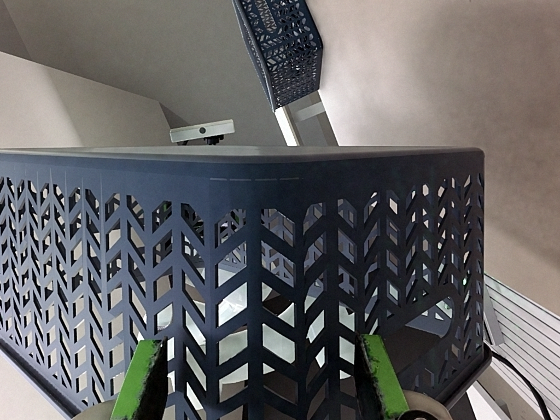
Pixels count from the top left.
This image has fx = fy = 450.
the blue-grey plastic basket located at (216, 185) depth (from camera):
135 mm
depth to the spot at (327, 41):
849 mm
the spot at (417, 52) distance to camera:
463 mm
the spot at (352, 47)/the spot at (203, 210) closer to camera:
the spot at (203, 210)
